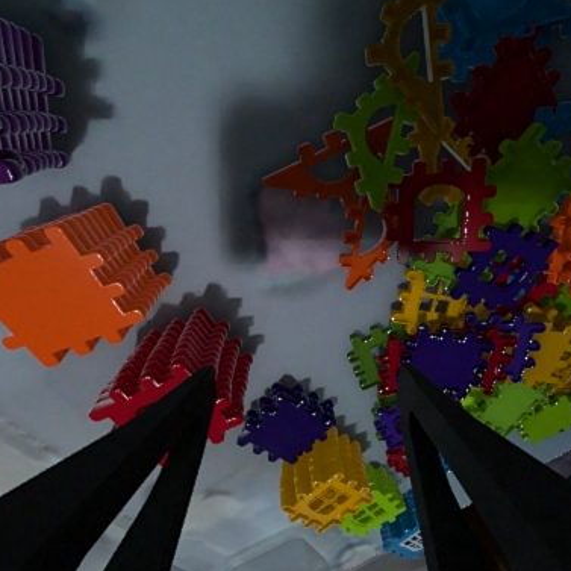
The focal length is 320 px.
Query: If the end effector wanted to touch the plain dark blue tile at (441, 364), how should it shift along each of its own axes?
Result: right 82 mm / down 68 mm / forward 79 mm
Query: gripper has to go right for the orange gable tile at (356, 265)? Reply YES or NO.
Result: YES
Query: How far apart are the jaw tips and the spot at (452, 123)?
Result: 138 mm
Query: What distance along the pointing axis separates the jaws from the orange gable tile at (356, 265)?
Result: 87 mm
